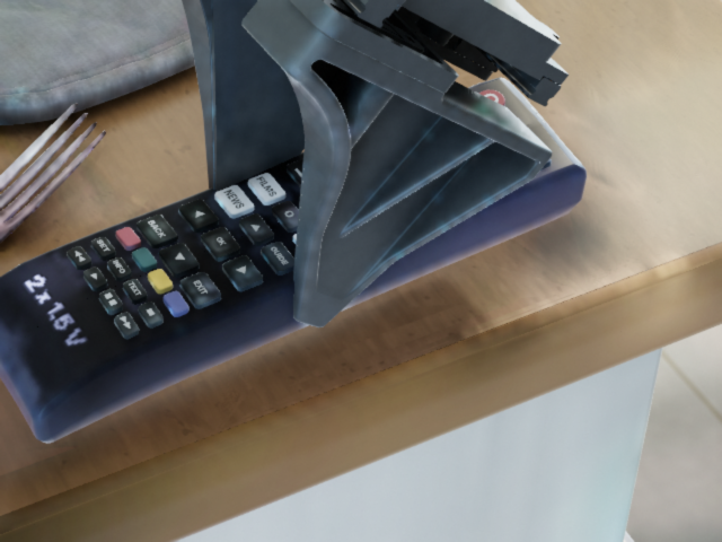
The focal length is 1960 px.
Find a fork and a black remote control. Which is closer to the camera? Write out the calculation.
Fork: at (6, 197), depth ≈ 58.9 cm
Black remote control: at (212, 298), depth ≈ 50.1 cm
Comparison: 50.1 < 58.9
Closer to the camera: black remote control
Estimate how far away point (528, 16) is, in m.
0.482
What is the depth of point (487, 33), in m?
0.458
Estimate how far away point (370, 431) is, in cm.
55.6
